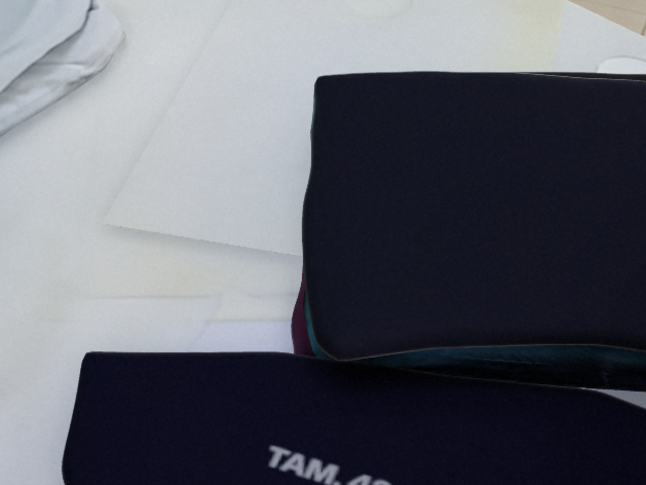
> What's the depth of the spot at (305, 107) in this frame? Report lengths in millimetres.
725
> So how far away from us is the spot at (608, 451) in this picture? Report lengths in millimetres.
510
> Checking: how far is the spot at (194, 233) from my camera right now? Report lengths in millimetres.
638
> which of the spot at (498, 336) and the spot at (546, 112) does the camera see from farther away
spot at (546, 112)
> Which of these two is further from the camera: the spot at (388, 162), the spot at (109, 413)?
spot at (388, 162)
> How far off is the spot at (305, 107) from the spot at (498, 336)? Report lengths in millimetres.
248
